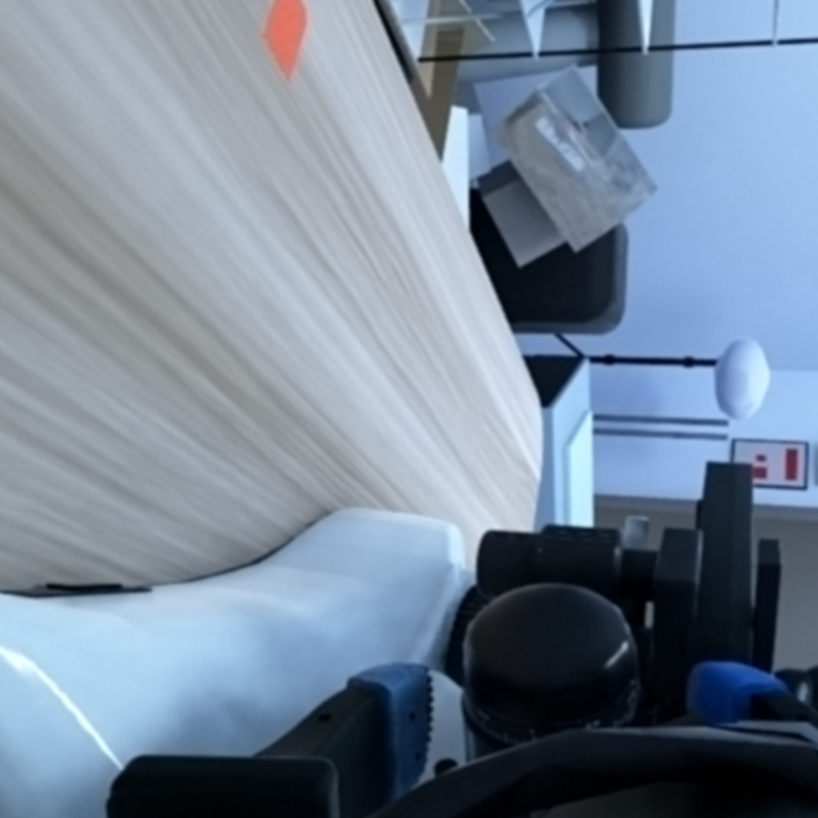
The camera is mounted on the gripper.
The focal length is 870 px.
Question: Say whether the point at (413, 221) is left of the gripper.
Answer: Yes.

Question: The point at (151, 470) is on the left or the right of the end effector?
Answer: To reach the point at (151, 470), the hand has to go left.

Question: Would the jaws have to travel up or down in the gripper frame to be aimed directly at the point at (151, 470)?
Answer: To aim directly at the point at (151, 470), the end effector must shift, in its own frame, up.

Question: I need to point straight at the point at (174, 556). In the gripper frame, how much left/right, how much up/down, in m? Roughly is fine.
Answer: In gripper coordinates, pointing the fingers straight at the point at (174, 556) calls for a shift of 0.12 metres to the left and 0.01 metres up.

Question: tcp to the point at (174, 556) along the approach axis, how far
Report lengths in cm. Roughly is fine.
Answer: The along-axis distance from the fingertips to the point at (174, 556) works out to 7 centimetres.

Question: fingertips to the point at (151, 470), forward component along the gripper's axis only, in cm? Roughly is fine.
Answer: The axial distance from the jaws to the point at (151, 470) is 6 centimetres.

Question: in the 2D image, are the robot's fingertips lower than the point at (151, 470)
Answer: Yes.

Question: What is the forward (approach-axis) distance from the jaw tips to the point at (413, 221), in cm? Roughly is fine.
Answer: Moving straight along its axis, the tool tip reaches the level of the point at (413, 221) after 28 centimetres.

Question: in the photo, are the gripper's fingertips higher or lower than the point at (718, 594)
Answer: In the photo, the gripper's fingertips appear lower than the point at (718, 594).

